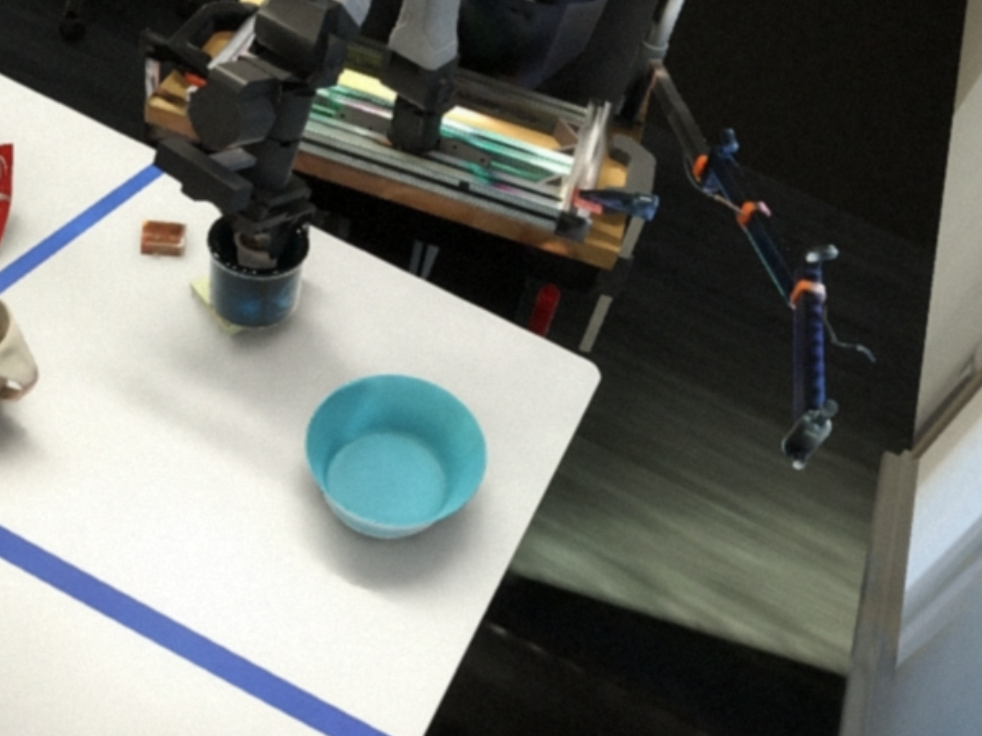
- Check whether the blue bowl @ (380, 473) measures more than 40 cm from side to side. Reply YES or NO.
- NO
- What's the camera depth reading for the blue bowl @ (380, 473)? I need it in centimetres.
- 100.0 cm
